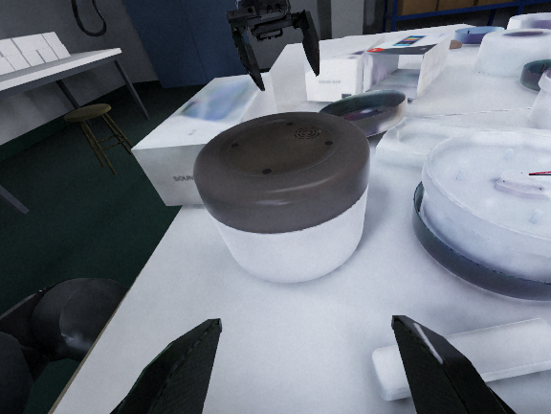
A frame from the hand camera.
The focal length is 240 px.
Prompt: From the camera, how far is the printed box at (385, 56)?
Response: Roughly 68 centimetres.

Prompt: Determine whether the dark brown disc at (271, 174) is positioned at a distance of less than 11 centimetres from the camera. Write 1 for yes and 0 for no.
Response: 0

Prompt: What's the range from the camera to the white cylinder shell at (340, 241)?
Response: Maybe 22 centimetres.

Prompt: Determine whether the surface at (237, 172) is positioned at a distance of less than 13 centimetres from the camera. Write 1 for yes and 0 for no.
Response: 0

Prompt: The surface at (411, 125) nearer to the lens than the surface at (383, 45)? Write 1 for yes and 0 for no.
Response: 1

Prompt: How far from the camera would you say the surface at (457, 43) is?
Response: Looks like 85 centimetres.

